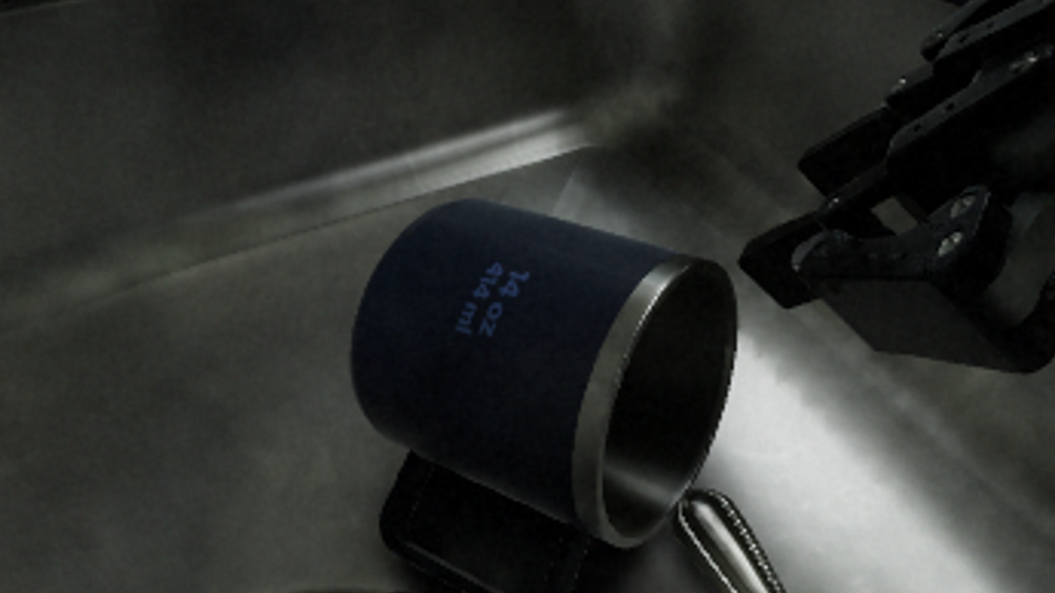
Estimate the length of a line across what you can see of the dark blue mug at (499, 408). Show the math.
True span ≈ 12.2 cm
Opposite edges: (348, 367), (702, 463)
Span in the image = sqrt((702 - 348)^2 + (463 - 367)^2) = 367 px
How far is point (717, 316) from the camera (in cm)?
32.3
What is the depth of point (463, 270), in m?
0.286
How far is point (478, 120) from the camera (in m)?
0.498
